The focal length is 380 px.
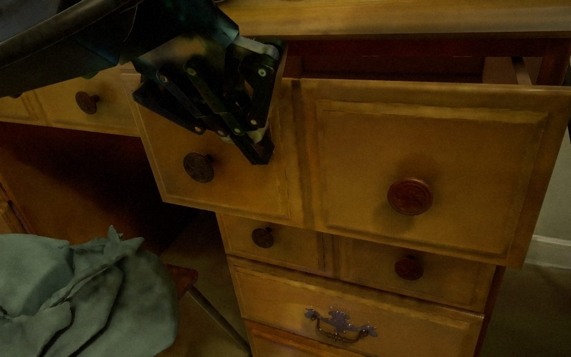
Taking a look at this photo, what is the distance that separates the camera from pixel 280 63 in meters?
0.22

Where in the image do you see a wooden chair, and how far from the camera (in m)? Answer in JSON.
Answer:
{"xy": [182, 274], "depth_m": 0.575}

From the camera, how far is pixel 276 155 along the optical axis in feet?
1.06

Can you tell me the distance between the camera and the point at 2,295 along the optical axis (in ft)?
1.46

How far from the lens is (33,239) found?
0.54 meters

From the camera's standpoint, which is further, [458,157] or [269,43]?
[458,157]

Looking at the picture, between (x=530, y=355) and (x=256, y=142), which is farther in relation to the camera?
(x=530, y=355)

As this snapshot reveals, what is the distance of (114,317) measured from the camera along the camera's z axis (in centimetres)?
44.5

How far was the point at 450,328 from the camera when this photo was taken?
1.542 ft

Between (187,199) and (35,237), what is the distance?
295 mm

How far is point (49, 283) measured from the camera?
48.8 centimetres

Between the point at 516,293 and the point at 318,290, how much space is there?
0.72 meters

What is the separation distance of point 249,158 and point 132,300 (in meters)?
0.26

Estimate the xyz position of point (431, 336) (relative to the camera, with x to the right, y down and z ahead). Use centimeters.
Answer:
(19.1, 20.6, 49.1)

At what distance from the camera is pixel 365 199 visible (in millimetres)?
311

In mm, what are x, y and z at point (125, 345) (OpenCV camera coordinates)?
(-187, 194, 439)

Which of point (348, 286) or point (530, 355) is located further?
point (530, 355)

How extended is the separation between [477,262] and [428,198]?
0.19 metres
